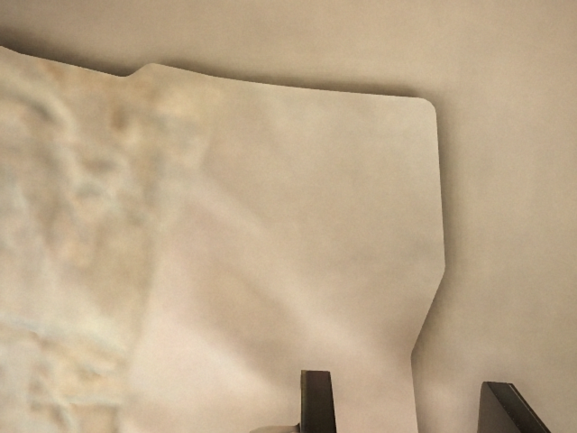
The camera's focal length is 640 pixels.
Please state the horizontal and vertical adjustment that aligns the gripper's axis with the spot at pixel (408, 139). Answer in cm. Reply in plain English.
The sideways and vertical offset from the gripper's axis to the spot at pixel (408, 139) is 0.2cm to the right and 6.9cm up.
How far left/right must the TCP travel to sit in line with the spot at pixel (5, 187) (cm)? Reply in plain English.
For the fingers to line up with the spot at pixel (5, 187), the hand should shift 10.5cm to the left.
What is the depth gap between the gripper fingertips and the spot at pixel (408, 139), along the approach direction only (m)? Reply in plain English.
The spot at pixel (408, 139) lies ahead of the gripper tips, along the gripper axis, by 0.012m.
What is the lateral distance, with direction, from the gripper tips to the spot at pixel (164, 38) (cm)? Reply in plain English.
Measured left/right from the fingertips, the spot at pixel (164, 38) sits 6.3cm to the left.
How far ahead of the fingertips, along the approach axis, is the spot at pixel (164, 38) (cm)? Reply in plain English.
The remaining forward travel before the fingers are even with the spot at pixel (164, 38) is 2.0cm.
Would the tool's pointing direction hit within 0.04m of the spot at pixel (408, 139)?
nope
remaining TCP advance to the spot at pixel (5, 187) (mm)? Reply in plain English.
The along-axis distance from the fingertips to the spot at pixel (5, 187) works out to 13mm.
